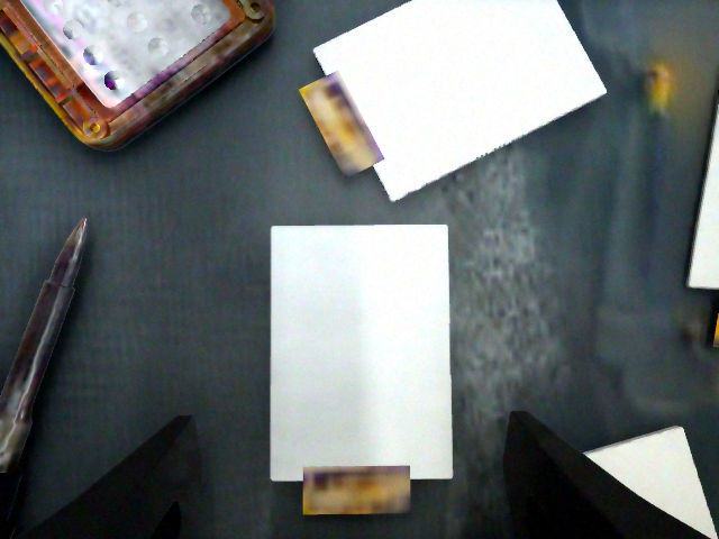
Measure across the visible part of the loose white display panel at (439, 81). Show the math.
Real size ≈ 6.5 cm
Edges: (324, 140), (566, 17)
Apparent size = √((566 − 324)² + (140 − 17)²) = 271 px
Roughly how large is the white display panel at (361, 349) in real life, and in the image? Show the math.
Real size ≈ 6.5 cm
Edges: (361, 225), (361, 514)
Apparent size = 514 − 225 = 289 px
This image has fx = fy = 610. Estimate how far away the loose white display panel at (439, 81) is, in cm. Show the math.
Depth = focal length × real size ÷ apparent size = 610 × 6.5 ÷ 271 = 14.6 cm
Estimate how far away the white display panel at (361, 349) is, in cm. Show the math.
Depth = focal length × real size ÷ apparent size = 610 × 6.5 ÷ 289 = 13.7 cm
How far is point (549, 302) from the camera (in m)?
0.144
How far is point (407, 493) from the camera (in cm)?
13.7
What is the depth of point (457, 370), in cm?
14.2
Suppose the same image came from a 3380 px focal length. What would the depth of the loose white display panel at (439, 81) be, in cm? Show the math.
Depth = focal length × real size ÷ apparent size = 3380 × 6.5 ÷ 271 = 81.1 cm
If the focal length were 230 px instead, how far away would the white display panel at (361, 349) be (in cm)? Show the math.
Depth = focal length × real size ÷ apparent size = 230 × 6.5 ÷ 289 = 5.2 cm
